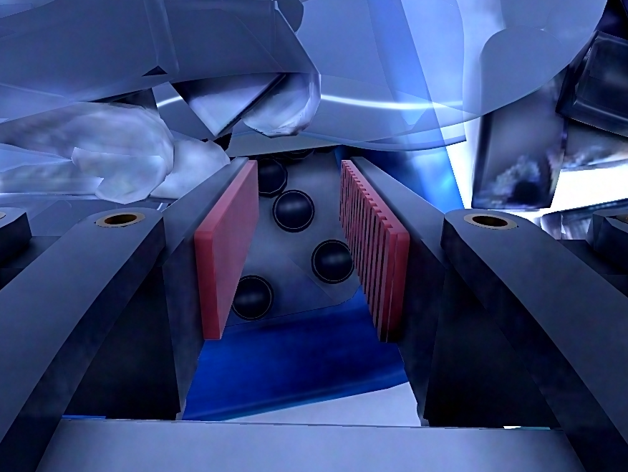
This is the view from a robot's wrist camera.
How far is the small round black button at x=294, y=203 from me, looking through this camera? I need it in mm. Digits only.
137
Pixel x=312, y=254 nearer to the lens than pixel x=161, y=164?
no
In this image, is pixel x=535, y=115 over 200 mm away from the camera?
no
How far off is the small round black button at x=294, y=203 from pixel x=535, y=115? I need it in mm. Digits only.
96
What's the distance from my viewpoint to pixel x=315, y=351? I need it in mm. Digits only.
117
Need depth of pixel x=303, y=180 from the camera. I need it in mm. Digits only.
144
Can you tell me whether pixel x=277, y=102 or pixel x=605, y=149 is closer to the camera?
pixel x=277, y=102
